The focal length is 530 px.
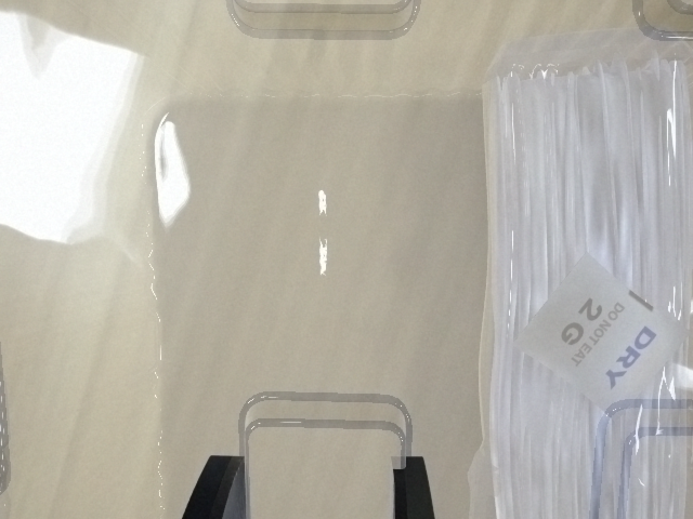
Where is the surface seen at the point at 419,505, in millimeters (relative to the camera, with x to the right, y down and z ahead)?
(14, 46, 99)

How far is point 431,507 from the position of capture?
98mm

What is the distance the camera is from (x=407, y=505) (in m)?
0.10

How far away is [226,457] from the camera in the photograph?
0.12m

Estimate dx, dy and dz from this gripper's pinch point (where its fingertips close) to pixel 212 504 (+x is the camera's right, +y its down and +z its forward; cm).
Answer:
(-1.8, -0.8, -2.2)

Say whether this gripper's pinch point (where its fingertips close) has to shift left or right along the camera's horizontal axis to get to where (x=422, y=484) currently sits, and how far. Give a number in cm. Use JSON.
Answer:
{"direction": "right", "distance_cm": 2.2}

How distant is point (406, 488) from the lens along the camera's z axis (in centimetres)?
10.4

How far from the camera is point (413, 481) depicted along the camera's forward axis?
4.20 inches

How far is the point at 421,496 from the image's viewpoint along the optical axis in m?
0.10

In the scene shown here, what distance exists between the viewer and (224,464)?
112 mm

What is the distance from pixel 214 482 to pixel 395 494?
35 millimetres

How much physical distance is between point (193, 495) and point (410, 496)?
41 mm

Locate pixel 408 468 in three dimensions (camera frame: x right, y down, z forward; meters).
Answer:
(0.013, 0.044, 0.112)

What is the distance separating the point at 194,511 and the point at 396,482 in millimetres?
39

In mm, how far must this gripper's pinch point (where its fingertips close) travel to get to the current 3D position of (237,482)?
20

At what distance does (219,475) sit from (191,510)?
12 mm

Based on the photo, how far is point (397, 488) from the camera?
0.10 metres

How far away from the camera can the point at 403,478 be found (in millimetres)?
108

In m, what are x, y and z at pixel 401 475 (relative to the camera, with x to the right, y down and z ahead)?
(0.011, 0.044, 0.109)
